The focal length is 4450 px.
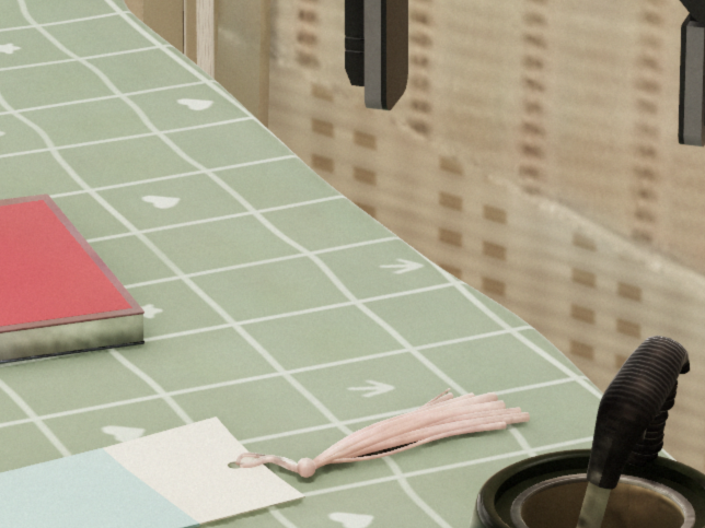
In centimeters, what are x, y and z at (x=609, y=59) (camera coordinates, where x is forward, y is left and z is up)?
(186.3, -10.8, 8.6)

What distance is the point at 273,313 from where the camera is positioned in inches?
64.58

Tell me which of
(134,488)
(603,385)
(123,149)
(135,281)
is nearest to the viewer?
(134,488)

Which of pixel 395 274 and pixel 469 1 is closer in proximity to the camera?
pixel 395 274

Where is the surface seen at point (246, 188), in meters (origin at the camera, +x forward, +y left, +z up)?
(1.754, 0.042, 0.030)

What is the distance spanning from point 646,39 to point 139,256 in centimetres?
27.2

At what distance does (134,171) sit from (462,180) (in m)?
0.213

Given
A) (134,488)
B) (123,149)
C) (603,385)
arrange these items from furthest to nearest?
(603,385)
(123,149)
(134,488)

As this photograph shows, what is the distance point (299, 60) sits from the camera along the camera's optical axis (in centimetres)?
197.5

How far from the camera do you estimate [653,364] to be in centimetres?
131.2

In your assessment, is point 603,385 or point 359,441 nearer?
point 359,441

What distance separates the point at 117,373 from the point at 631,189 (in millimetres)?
358

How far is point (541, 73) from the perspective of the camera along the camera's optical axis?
1889 millimetres

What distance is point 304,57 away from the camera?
6.469 ft

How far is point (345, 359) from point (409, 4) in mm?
354

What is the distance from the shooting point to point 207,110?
183.3 centimetres

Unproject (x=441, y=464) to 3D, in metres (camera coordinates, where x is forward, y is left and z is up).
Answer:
(1.522, -0.031, -0.068)

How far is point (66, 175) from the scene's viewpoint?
176.6cm

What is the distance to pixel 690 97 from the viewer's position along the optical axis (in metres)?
1.240

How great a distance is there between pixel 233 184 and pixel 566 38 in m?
0.191

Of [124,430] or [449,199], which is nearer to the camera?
[124,430]

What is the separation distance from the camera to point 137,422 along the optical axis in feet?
5.092

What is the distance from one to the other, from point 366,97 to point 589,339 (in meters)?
0.660
